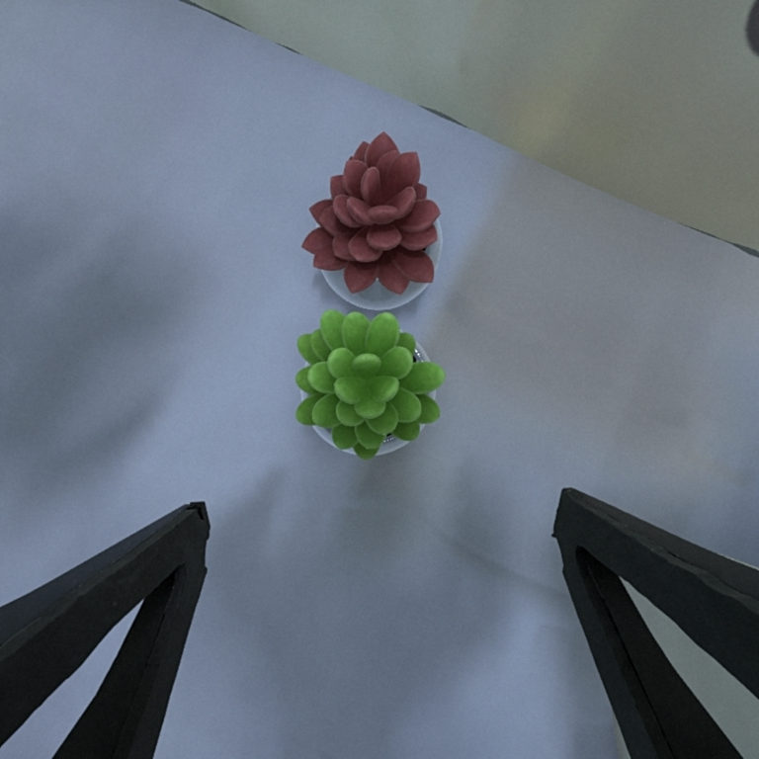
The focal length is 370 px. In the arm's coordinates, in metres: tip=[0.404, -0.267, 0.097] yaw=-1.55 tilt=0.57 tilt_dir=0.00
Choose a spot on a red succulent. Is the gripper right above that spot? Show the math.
Red succulent: pixel (377, 210)
Spot straight below the gripper: (376, 471)
Error right in the picture ~ 0.003 m
Error up in the picture ~ 0.104 m
Picture right, in the arm's axes = (cos(yaw), sin(yaw)) = (cos(-1.55), sin(-1.55)) = (0.021, -1.000)
Picture up, in the arm's axes = (-sin(yaw), cos(yaw)) = (1.000, 0.021)
Move = error right * picture right + error up * picture up = 0.003 * (0.021, -1.000) + 0.104 * (1.000, 0.021) = (0.104, -0.001) m
New position = tip + move = (0.404, -0.267) + (0.104, -0.001) = (0.508, -0.268) m
Distance to move = sqrt(0.104**2 + (-0.001)**2) = 0.104 m
Lined up (within 0.02 m)? 0.104 >= 0.02, so no
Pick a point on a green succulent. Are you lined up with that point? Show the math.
Green succulent: pixel (374, 412)
Spot straight below the gripper: (376, 471)
Error right in the picture ~ 0.000 m
Error up in the picture ~ 0.028 m
Picture right, in the arm's axes = (cos(yaw), sin(yaw)) = (cos(-1.55), sin(-1.55)) = (0.021, -1.000)
Picture up, in the arm's axes = (-sin(yaw), cos(yaw)) = (1.000, 0.021)
Move = error right * picture right + error up * picture up = 0.000 * (0.021, -1.000) + 0.028 * (1.000, 0.021) = (0.028, 0.001) m
New position = tip + move = (0.404, -0.267) + (0.028, 0.001) = (0.432, -0.266) m
Distance to move = sqrt(0.028**2 + 0.001**2) = 0.028 m
Lined up (within 0.02 m)? 0.028 >= 0.02, so no
